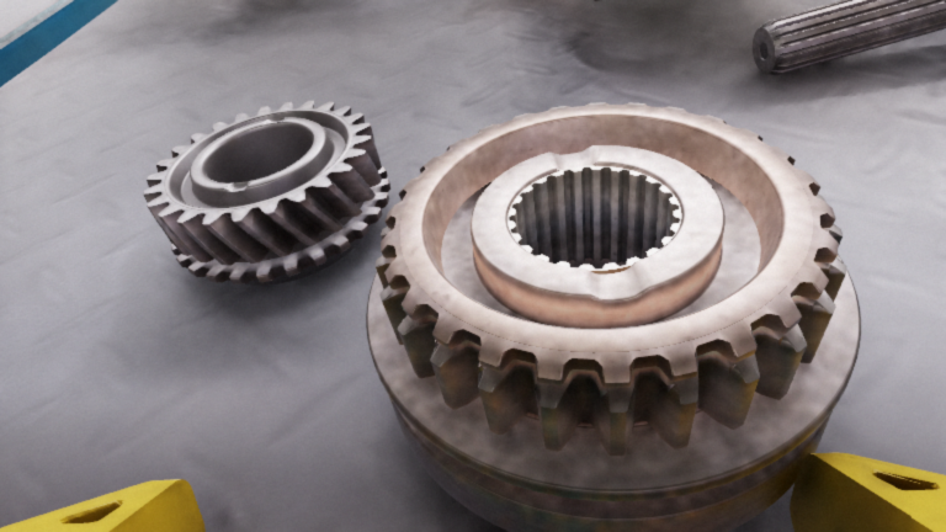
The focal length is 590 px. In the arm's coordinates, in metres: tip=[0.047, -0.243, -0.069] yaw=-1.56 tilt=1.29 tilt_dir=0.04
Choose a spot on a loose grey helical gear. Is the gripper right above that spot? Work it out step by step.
Loose grey helical gear: at (322, 168)
Where the gripper would land: (497, 513)
Gap right in the image ≈ -0.045 m
Gap up in the image ≈ 0.098 m
Image right, in the arm's axes = (cos(yaw), sin(yaw)) = (cos(-1.56), sin(-1.56)) = (0.011, -1.000)
Image up, in the arm's axes = (-sin(yaw), cos(yaw)) = (1.000, 0.011)
Move = gap right · image right + gap up · image up = -0.045 · (0.011, -1.000) + 0.098 · (1.000, 0.011) = (0.098, 0.046) m
Goal = tip + move = (0.047, -0.243) + (0.098, 0.046) = (0.145, -0.197) m
Length of the move = √(0.098² + 0.046²) = 0.108 m
Lined up (within 0.02 m)? 0.108 ≥ 0.02, so no
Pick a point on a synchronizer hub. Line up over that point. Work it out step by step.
Synchronizer hub: at (686, 267)
Where the gripper would land: (497, 513)
Gap right in the image ≈ 0.031 m
Gap up in the image ≈ 0.016 m
Image right, in the arm's axes = (cos(yaw), sin(yaw)) = (cos(-1.56), sin(-1.56)) = (0.011, -1.000)
Image up, in the arm's axes = (-sin(yaw), cos(yaw)) = (1.000, 0.011)
Move = gap right · image right + gap up · image up = 0.031 · (0.011, -1.000) + 0.016 · (1.000, 0.011) = (0.016, -0.031) m
Goal = tip + move = (0.047, -0.243) + (0.016, -0.031) = (0.063, -0.274) m
Length of the move = √(0.016² + (-0.031)²) = 0.035 m
Lined up before moving (within 0.02 m)? 0.035 ≥ 0.02, so no
